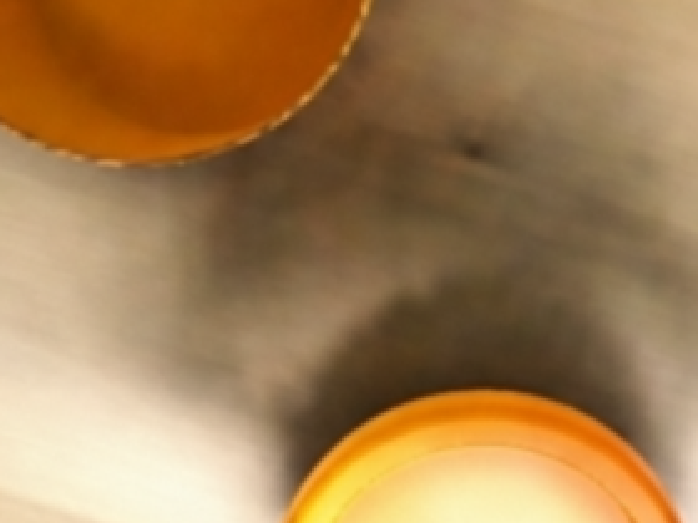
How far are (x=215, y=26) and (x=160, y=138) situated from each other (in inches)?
0.98

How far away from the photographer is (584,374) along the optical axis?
13.6cm

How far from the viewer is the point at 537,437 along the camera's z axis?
11.5cm

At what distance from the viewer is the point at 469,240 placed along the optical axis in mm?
135

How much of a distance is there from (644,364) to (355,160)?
0.074 m

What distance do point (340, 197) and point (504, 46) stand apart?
46mm

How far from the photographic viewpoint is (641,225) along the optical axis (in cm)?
12.9

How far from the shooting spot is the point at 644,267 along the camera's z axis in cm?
13.0

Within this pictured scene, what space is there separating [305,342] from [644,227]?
0.075 metres

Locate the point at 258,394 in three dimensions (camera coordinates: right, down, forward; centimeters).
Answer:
(-1.8, 2.8, 14.9)

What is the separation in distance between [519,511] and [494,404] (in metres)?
0.022

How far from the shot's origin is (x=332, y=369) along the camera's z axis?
0.476 feet

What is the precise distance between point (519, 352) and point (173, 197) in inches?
3.09

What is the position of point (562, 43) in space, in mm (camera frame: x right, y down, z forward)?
(43, -44, 125)

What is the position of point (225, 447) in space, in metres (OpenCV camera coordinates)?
(-0.024, 0.039, 0.152)

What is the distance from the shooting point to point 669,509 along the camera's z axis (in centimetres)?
11.4

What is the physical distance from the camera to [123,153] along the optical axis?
0.392ft

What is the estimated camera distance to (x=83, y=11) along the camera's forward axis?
138 millimetres
